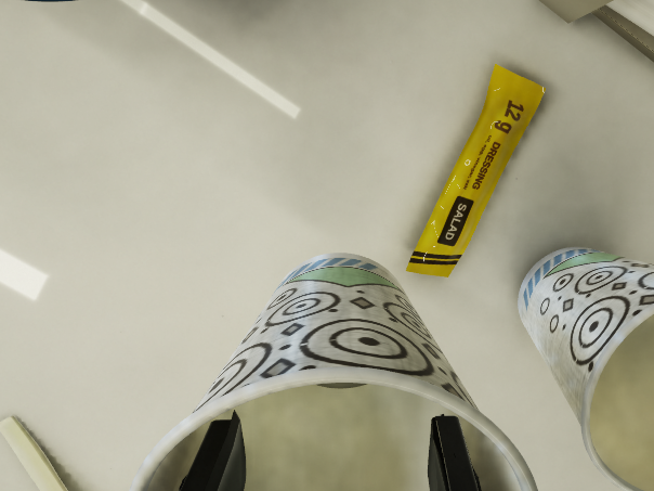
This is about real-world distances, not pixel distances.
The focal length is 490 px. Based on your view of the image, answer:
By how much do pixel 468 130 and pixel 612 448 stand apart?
0.16 m

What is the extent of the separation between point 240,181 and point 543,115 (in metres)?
0.16

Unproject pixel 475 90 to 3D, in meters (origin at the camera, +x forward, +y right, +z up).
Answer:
(0.248, 0.076, 0.078)

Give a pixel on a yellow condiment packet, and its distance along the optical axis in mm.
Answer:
[460,208], 249 mm

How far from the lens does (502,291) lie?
0.27 meters

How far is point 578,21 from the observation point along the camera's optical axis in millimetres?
239

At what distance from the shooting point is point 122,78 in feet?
0.83

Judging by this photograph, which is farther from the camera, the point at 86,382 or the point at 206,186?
the point at 86,382

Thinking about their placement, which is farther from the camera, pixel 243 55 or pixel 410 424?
pixel 243 55

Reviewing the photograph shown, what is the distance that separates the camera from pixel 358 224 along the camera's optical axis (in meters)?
0.27

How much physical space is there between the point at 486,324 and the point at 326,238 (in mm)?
104

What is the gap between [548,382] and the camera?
0.925 ft

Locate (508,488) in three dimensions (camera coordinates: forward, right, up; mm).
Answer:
(107, 41, -55)

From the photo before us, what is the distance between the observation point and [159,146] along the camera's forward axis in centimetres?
26.1

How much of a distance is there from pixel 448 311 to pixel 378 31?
0.15m

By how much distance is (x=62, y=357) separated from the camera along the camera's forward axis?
0.951 ft

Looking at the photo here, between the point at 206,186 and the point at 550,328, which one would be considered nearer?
the point at 550,328

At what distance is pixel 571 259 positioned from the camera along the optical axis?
23.8 cm
